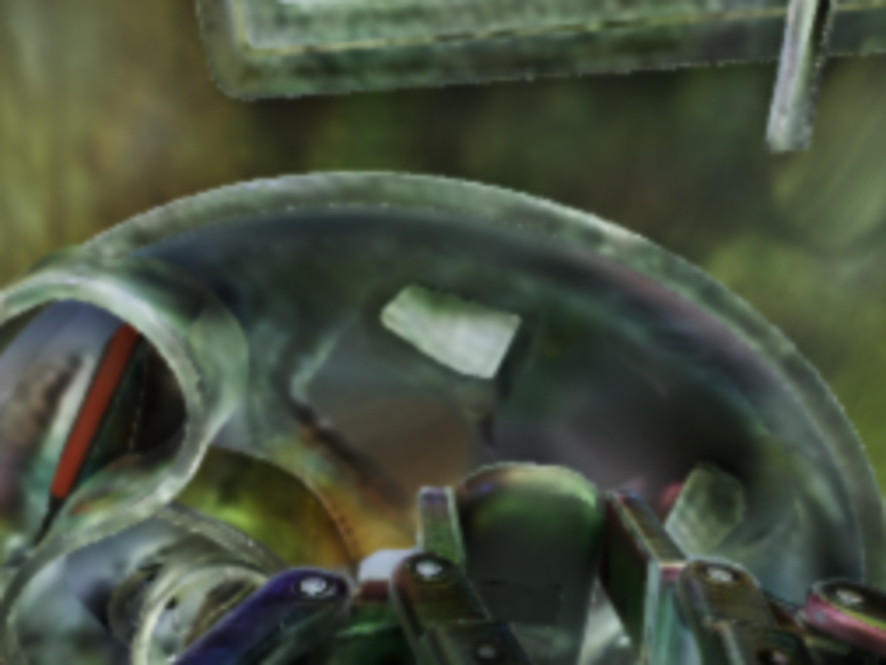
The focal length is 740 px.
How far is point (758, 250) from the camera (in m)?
0.205
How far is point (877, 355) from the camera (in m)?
0.219
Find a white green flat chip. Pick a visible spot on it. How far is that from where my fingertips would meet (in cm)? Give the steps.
Where the fingertips would meet: at (524, 528), depth ≈ 16.8 cm
White green flat chip: at (432, 323), depth ≈ 20.1 cm
Forward = object depth - fingertip depth = 20.1 - 16.8 = 3.3 cm
Right of the fingertips ≈ -2.0 cm
Down from the fingertips ≈ -5.0 cm
Distance = √(forward² + right² + down²) = √(3.3² + (-2.0)² + (-5.0)²) = 6.3 cm
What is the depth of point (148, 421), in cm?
21.1
